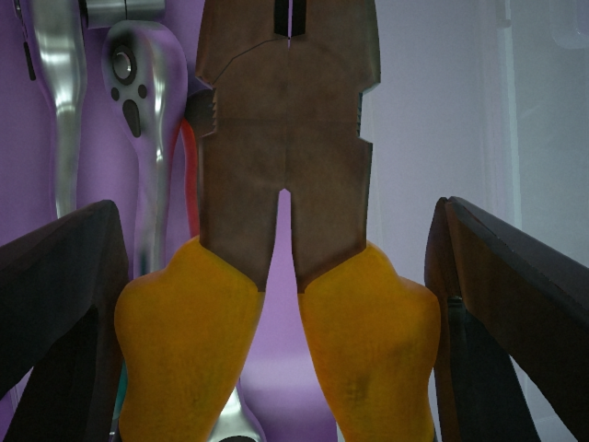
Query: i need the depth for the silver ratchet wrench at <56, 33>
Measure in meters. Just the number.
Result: 0.17
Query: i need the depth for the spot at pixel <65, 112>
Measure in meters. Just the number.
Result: 0.18
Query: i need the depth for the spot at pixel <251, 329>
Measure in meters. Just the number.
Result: 0.08
